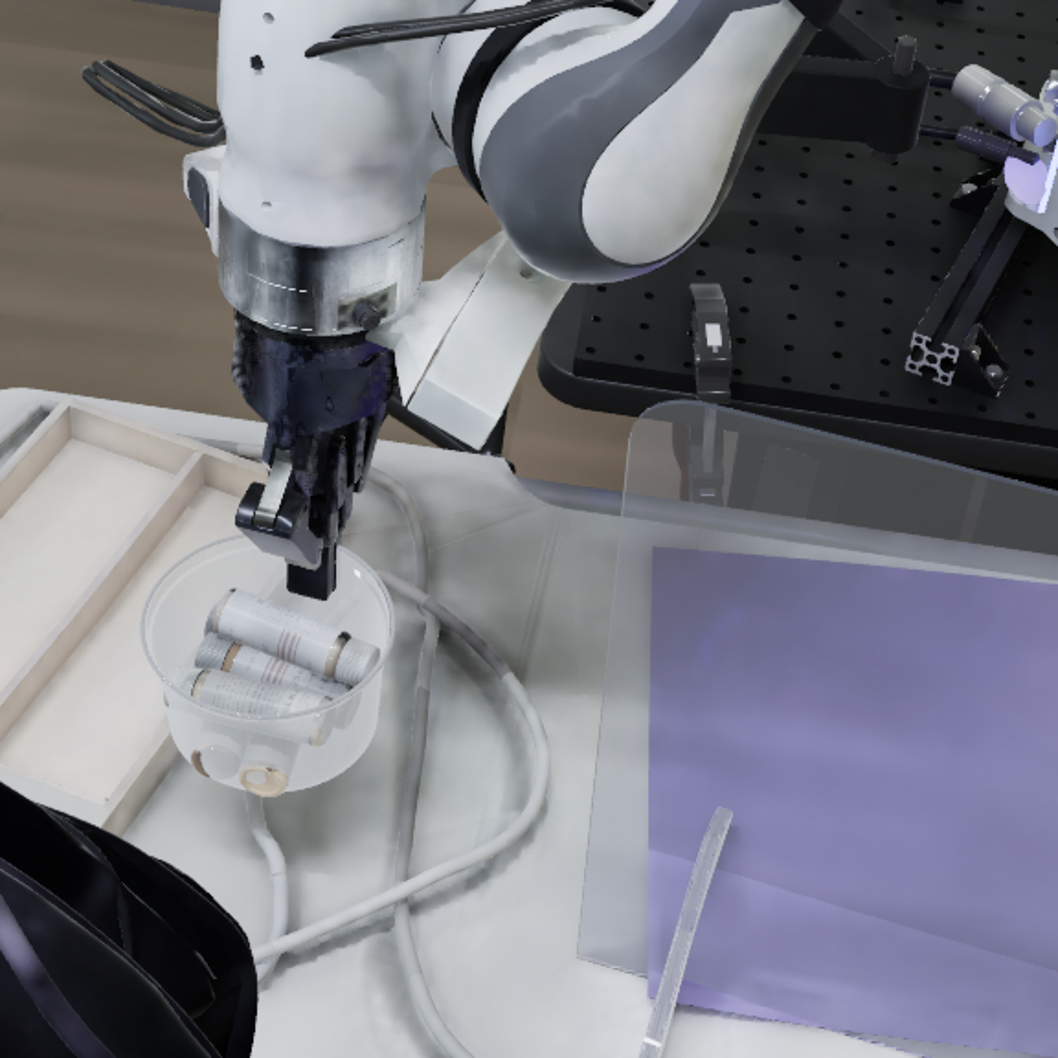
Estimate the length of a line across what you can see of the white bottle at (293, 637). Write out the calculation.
True span: about 6.3 cm
Opposite edges: (217, 607), (339, 656)
Apparent span = sqrt((339 - 217)^2 + (656 - 607)^2) = 131 px
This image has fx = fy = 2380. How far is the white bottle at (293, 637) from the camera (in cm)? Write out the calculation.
Distance = focal length * true span / apparent span = 2380 * 6.3 / 131 = 114.5 cm
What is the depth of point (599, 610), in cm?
133.7
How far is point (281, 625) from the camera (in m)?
1.112
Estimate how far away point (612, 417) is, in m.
2.531
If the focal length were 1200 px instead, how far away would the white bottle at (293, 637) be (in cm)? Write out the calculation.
Distance = focal length * true span / apparent span = 1200 * 6.3 / 131 = 57.7 cm
